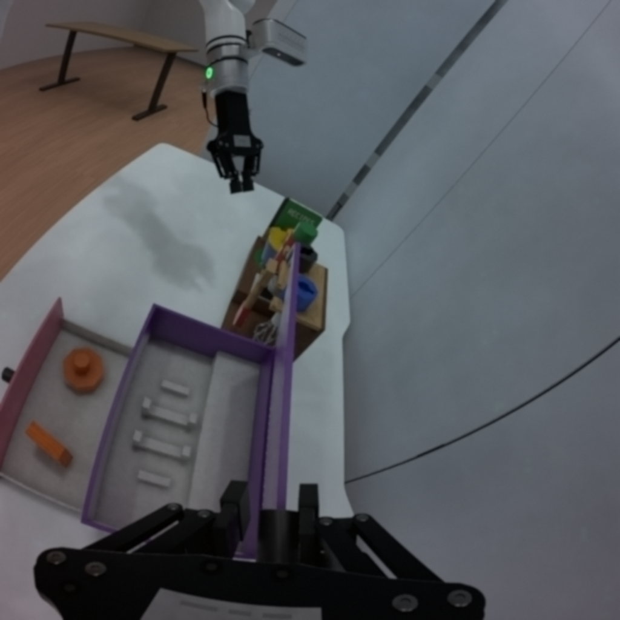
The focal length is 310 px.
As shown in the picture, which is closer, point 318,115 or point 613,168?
point 613,168

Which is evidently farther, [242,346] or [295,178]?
[295,178]

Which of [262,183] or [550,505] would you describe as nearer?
[550,505]

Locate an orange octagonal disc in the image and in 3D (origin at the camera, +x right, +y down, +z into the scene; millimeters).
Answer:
[77, 361], at (-255, 57, 269)

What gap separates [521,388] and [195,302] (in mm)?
456

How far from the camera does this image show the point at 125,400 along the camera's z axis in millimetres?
255

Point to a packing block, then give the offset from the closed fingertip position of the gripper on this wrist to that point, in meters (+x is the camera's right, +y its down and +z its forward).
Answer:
(42, 438), offset (-0.236, 0.049, 0.093)

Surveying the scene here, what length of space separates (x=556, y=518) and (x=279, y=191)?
3.361 feet

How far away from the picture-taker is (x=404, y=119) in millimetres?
801

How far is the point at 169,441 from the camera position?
0.856ft

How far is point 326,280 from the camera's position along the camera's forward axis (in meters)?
0.411

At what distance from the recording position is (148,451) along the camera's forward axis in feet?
0.797

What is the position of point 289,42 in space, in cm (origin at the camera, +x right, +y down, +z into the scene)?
(-2.5, -33.2, 28.1)

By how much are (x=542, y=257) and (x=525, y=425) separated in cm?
18.8

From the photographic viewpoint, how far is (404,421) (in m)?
0.393

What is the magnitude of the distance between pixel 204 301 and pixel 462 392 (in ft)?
1.295

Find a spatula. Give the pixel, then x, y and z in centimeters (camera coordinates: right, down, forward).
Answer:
(261, 284), at (-5.8, -3.1, 36.8)

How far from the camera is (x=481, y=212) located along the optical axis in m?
0.398

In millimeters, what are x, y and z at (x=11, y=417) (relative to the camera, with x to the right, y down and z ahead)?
(-308, 111, 198)

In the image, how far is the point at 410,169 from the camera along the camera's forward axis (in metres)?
0.654
